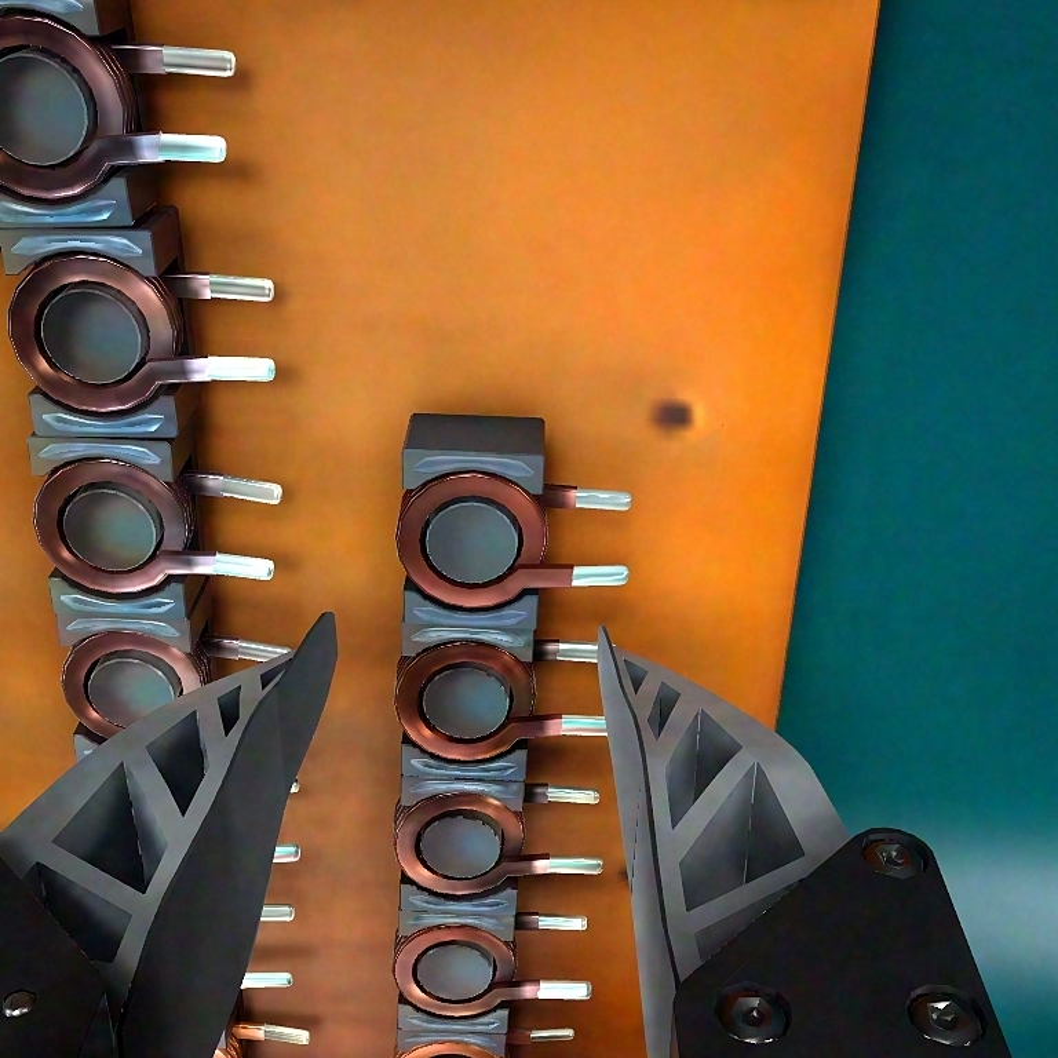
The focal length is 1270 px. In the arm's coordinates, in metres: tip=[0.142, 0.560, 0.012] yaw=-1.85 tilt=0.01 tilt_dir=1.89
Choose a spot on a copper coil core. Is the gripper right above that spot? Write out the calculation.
Copper coil core: at (128, 565)
Going straight down, the gripper lands at: (476, 524)
Error right in the image ≈ -0.057 m
Error up in the image ≈ -0.008 m
Image right, in the arm's axes = (cos(yaw), sin(yaw)) = (cos(-1.85), sin(-1.85)) = (-0.276, -0.961)
Image up, in the arm's axes = (-sin(yaw), cos(yaw)) = (0.961, -0.276)
Move = error right * image right + error up * image up = -0.057 * (-0.276, -0.961) + (-0.008) * (0.961, -0.276) = (0.008, 0.057) m
Goal = tip + move = (0.142, 0.560) + (0.008, 0.057) = (0.150, 0.617) m
Distance to move = sqrt(0.008^2 + 0.057^2) = 0.058 m
Lined up (within 0.02 m)? 0.058 >= 0.02, so no
